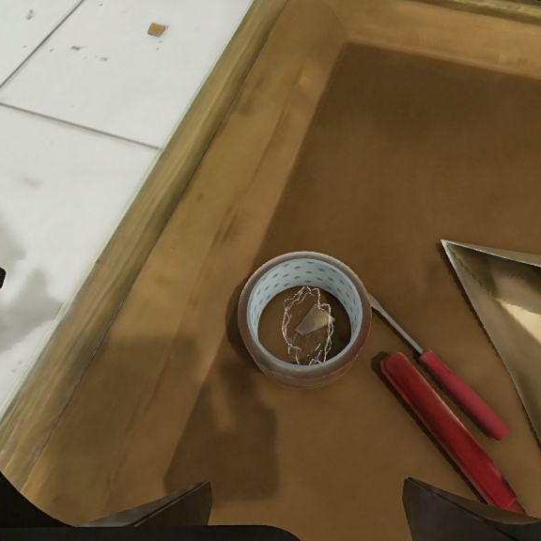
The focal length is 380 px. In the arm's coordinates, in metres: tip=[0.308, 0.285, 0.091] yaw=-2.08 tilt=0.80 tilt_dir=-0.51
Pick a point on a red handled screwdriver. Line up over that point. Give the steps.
Red handled screwdriver: pixel (459, 394)
Where the gripper would land: (305, 466)
Error right in the image ≈ 0.122 m
Error up in the image ≈ 0.050 m
Image right, in the arm's axes = (cos(yaw), sin(yaw)) = (cos(-2.08), sin(-2.08)) = (-0.487, -0.873)
Image up, in the arm's axes = (-sin(yaw), cos(yaw)) = (0.873, -0.487)
Move = error right × image right + error up × image up = 0.122 × (-0.487, -0.873) + 0.050 × (0.873, -0.487) = (-0.016, -0.131) m
Goal = tip + move = (0.308, 0.285) + (-0.016, -0.131) = (0.292, 0.154) m
Length of the move = √((-0.016)² + (-0.131)²) = 0.132 m
Lined up before the move (within 0.02 m)? 0.132 ≥ 0.02, so no
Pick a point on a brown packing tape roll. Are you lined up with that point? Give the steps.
Brown packing tape roll: pixel (284, 275)
Where the gripper would land: (305, 466)
Error right in the image ≈ -0.016 m
Error up in the image ≈ 0.145 m
Image right, in the arm's axes = (cos(yaw), sin(yaw)) = (cos(-2.08), sin(-2.08)) = (-0.487, -0.873)
Image up, in the arm's axes = (-sin(yaw), cos(yaw)) = (0.873, -0.487)
Move = error right × image right + error up × image up = -0.016 × (-0.487, -0.873) + 0.145 × (0.873, -0.487) = (0.134, -0.057) m
Goal = tip + move = (0.308, 0.285) + (0.134, -0.057) = (0.442, 0.228) m
Length of the move = √(0.134² + (-0.057)²) = 0.146 m
Lined up (within 0.02 m)? 0.146 ≥ 0.02, so no
